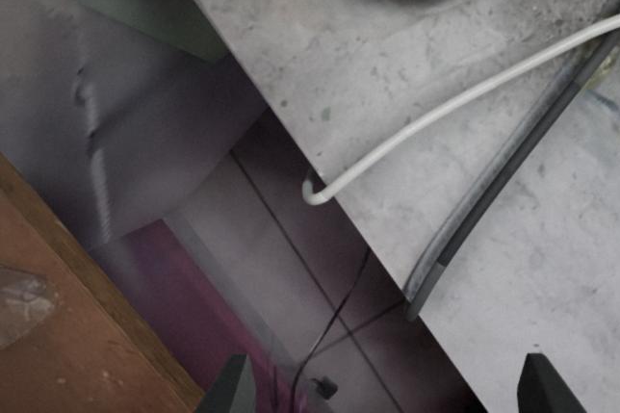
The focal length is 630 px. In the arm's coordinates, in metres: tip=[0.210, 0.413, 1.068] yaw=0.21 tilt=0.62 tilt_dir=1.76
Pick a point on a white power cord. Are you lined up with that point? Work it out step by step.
White power cord: pixel (518, 70)
Going straight down, the gripper lands at: (359, 155)
Offset right in the image ≈ 0.043 m
Offset up in the image ≈ 0.064 m
Image right, in the arm's axes = (cos(yaw), sin(yaw)) = (cos(0.21), sin(0.21)) = (0.978, 0.208)
Image up, in the arm's axes = (-sin(yaw), cos(yaw)) = (-0.208, 0.978)
Move = offset right × image right + offset up × image up = 0.043 × (0.978, 0.208) + 0.064 × (-0.208, 0.978) = (0.029, 0.072) m
Goal = tip + move = (0.210, 0.413) + (0.029, 0.072) = (0.239, 0.485) m
Distance to move = √(0.029² + 0.072²) = 0.078 m
Lined up (within 0.02 m)? 0.078 ≥ 0.02, so no
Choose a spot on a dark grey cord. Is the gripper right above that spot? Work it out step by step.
Dark grey cord: pixel (564, 98)
Going straight down, the gripper lands at: (359, 155)
Offset right in the image ≈ 0.059 m
Offset up in the image ≈ 0.057 m
Image right, in the arm's axes = (cos(yaw), sin(yaw)) = (cos(0.21), sin(0.21)) = (0.978, 0.208)
Image up, in the arm's axes = (-sin(yaw), cos(yaw)) = (-0.208, 0.978)
Move = offset right × image right + offset up × image up = 0.059 × (0.978, 0.208) + 0.057 × (-0.208, 0.978) = (0.046, 0.068) m
Goal = tip + move = (0.210, 0.413) + (0.046, 0.068) = (0.256, 0.481) m
Distance to move = √(0.046² + 0.068²) = 0.082 m
Lined up (within 0.02 m)? 0.082 ≥ 0.02, so no
